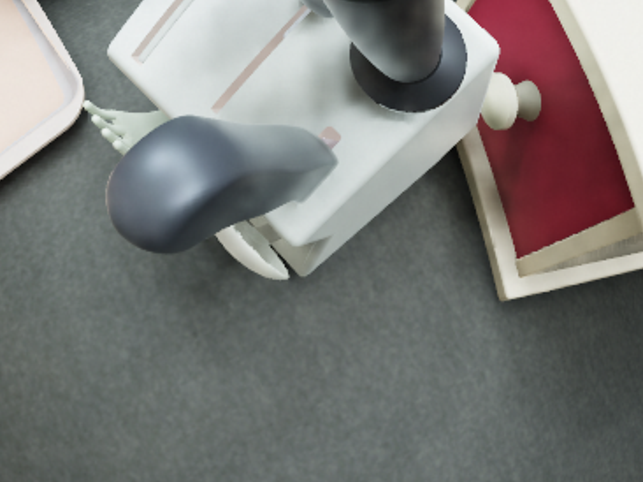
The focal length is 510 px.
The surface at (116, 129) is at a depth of 5 in.
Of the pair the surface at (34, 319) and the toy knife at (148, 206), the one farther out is the surface at (34, 319).
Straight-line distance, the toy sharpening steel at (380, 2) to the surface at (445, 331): 8 in.
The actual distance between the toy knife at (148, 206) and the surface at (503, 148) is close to 8 in.
